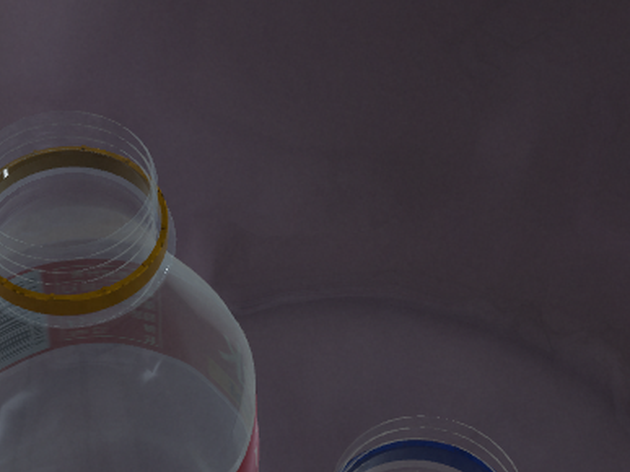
In this image, which is closer: the spot at pixel <155, 270> or the spot at pixel <243, 471>?
spot at pixel <155, 270>
Please give distance of the spot at pixel <101, 300> from the spot at pixel <158, 196>. I need it in m. Digits only.
0.020
Camera-to-clear plastic bottle at <48, 399> range? I need it in m. Digits only.
0.240
Give me the range from the camera to the spot at pixel <23, 290>. I need it in m. Digits only.
0.224
What's the depth of the spot at pixel <158, 196> in this frame? I need it in m. Digits only.
0.237
From the camera, how far is the spot at pixel <101, 300>? I need it in m. Digits only.
0.226
Give me the depth of the spot at pixel <122, 298>. I need it in m. Digits only.
0.228
Compute the depth of the spot at pixel <161, 249> in camera coordinates. I need it in m. Digits only.
0.231
